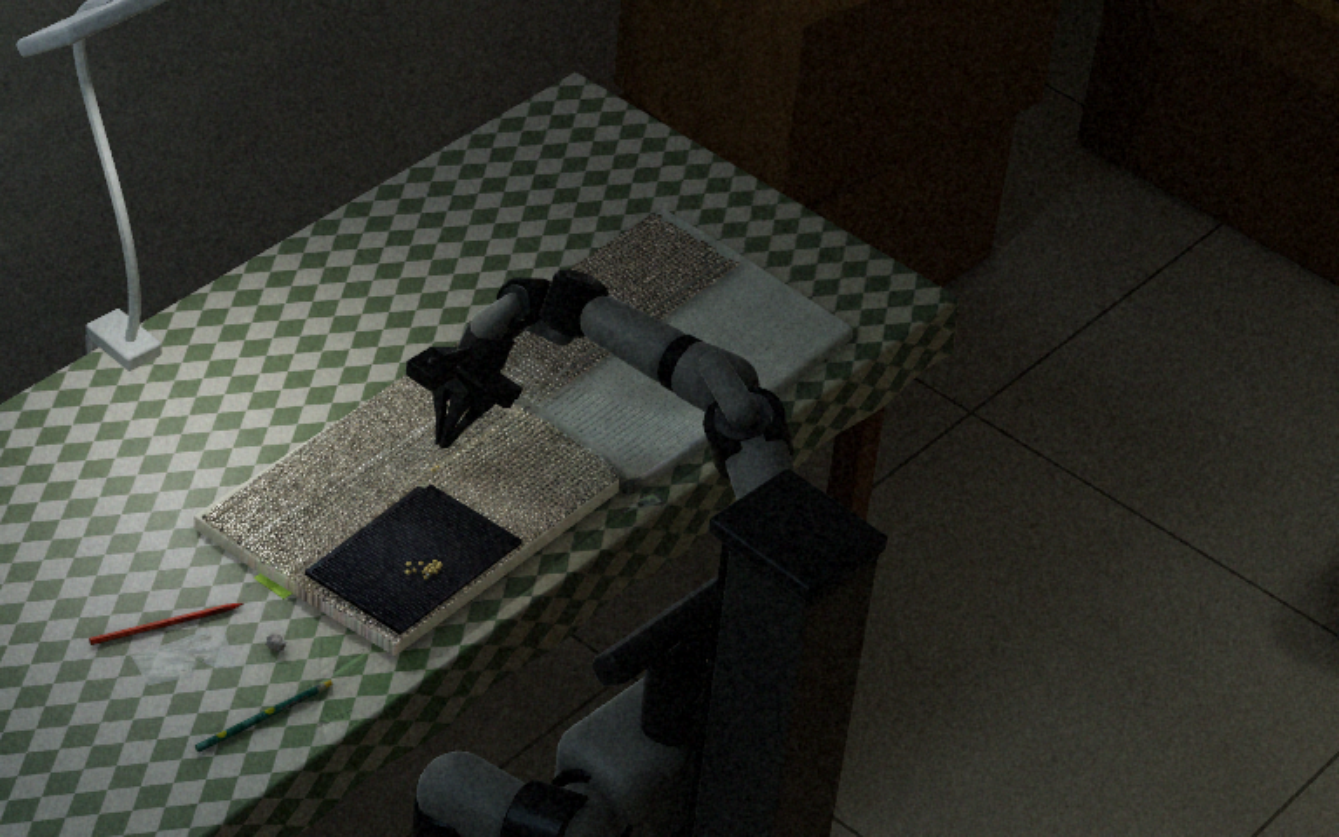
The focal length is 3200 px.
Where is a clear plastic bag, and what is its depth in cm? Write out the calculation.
Location: (182, 663)
Edge pixels: (138, 668), (230, 646)
Span in the image = √((230 - 138)² + (668 - 646)²) = 95 px
Physical span ≈ 10.1 cm
Distance from the camera = focal length · physical span / span in the image = 3200 · 10.1 / 95 = 340.2 cm
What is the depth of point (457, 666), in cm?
347.5
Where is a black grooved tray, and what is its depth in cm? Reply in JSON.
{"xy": [478, 546], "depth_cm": 355.8}
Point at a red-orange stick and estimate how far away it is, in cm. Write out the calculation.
Location: (115, 635)
Edge pixels: (89, 641), (243, 603)
Span in the image = √((243 - 89)² + (641 - 603)²) = 159 px
Physical span ≈ 17.3 cm
Distance from the camera = focal length · physical span / span in the image = 3200 · 17.3 / 159 = 348.2 cm
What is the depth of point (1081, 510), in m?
4.803
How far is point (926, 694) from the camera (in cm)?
448.7
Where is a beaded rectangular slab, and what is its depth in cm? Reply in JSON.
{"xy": [396, 433], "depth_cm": 369.5}
